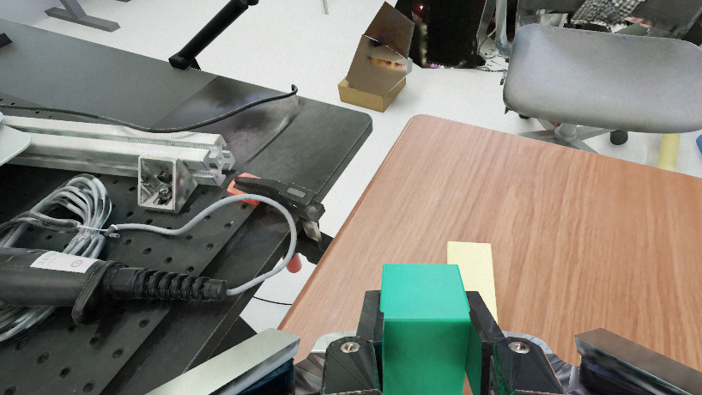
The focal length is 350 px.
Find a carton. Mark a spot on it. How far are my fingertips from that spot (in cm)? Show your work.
Where the fingertips would meet: pixel (421, 315), depth ≈ 13.1 cm
Carton: pixel (388, 27), depth ≈ 139.4 cm
Forward = object depth - fingertip depth = 139.4 - 13.1 = 126.3 cm
Right of the fingertips ≈ -4.4 cm
Down from the fingertips ≈ -74.9 cm
Distance = √(forward² + right² + down²) = √(126.3² + (-4.4)² + (-74.9)²) = 146.9 cm
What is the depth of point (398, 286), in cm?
12.0
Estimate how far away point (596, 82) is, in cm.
80.4
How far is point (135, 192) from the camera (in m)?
0.369
